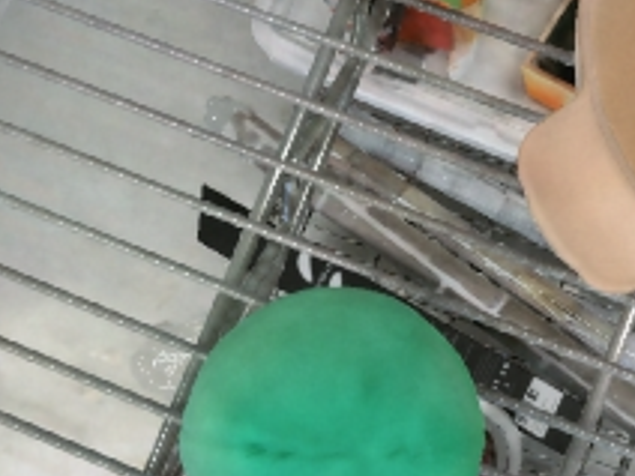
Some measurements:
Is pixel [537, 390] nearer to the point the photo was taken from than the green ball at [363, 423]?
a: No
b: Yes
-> a
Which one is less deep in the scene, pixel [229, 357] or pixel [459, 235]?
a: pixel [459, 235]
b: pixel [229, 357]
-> b
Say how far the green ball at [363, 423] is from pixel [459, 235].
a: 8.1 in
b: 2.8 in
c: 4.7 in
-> b
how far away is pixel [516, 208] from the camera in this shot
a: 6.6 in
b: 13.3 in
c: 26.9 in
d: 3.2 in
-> c
